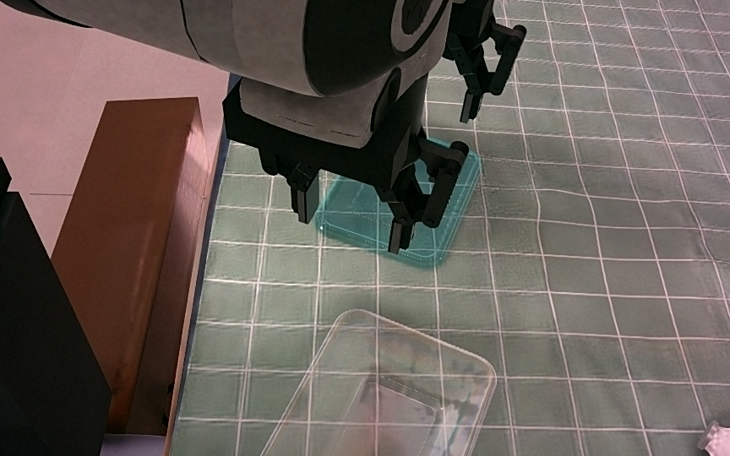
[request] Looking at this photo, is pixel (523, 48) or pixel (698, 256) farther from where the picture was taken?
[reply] It's pixel (523, 48).
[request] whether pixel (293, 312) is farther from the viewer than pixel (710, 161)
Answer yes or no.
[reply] no
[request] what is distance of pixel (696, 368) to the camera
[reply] About 22 in from the camera.
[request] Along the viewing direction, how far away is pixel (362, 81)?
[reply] I'd estimate 10 in.
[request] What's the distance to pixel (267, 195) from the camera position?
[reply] Pixel (267, 195) sits about 25 in away.
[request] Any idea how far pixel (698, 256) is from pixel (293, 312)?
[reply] Roughly 14 in.
